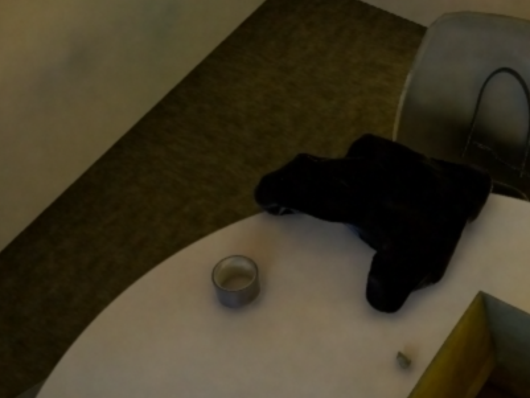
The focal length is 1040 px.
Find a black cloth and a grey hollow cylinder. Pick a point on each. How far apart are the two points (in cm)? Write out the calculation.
Black cloth: pixel (427, 221), depth: about 197.2 cm
Grey hollow cylinder: pixel (238, 296), depth: about 194.8 cm
Offset across the image: about 38.3 cm
Depth offset = 197.2 - 194.8 = 2.4 cm
Straight-line distance = sqrt(offset across the image^2 + depth offset^2) = sqrt(38.3^2 + 2.4^2) = 38.4 cm
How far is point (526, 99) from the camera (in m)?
2.235
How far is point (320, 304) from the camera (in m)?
1.977
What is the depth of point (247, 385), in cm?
186.6
